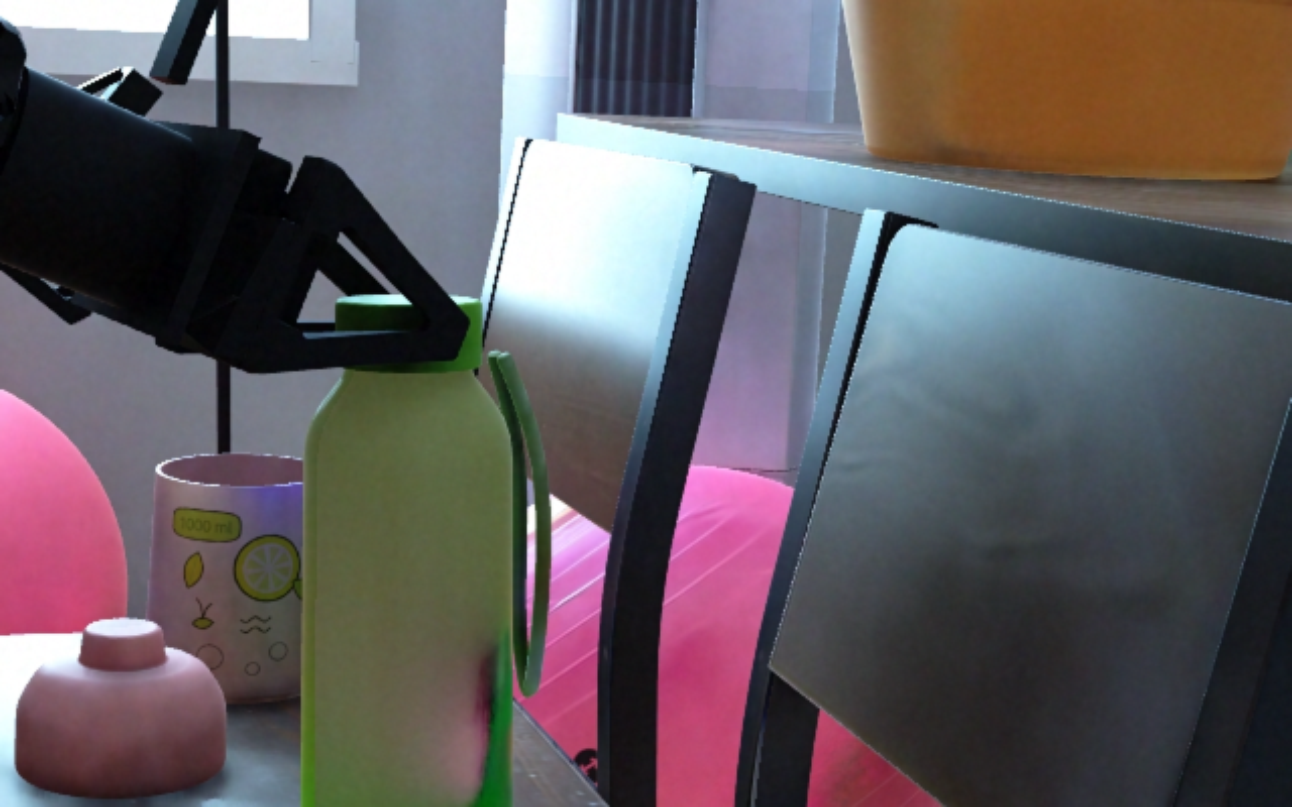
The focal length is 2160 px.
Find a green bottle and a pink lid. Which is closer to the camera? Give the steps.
Green bottle: at (428, 567), depth ~ 68.8 cm
Pink lid: at (154, 739), depth ~ 108.4 cm
Comparison: 68.8 < 108.4
Answer: green bottle
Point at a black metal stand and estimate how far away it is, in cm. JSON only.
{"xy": [223, 37], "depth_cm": 221.1}
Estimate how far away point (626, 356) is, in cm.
114.3
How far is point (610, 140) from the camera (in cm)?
141.1
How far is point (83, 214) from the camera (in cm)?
62.7
